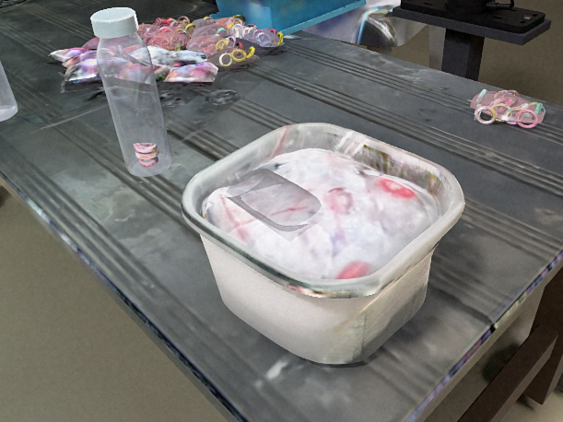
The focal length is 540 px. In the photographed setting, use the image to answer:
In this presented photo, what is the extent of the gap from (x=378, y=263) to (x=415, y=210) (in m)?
0.049

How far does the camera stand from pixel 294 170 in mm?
357

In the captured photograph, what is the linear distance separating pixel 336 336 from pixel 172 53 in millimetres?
526

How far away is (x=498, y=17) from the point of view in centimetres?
73.3

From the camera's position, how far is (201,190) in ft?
1.148

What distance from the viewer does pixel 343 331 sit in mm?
303

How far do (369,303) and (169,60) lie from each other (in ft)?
1.709

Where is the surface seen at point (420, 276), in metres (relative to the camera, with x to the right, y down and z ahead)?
(0.085, 0.040, 0.331)

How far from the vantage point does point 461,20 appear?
75.5cm

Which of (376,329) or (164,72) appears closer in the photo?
(376,329)

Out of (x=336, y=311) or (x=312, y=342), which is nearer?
(x=336, y=311)

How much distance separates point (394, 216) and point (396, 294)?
1.78 inches

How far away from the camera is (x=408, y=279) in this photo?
1.034ft

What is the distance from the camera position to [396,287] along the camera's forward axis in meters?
0.307

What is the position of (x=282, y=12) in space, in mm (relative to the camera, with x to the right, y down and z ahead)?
(1, -296, 801)

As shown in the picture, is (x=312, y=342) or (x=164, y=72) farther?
(x=164, y=72)

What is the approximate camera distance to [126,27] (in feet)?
1.431
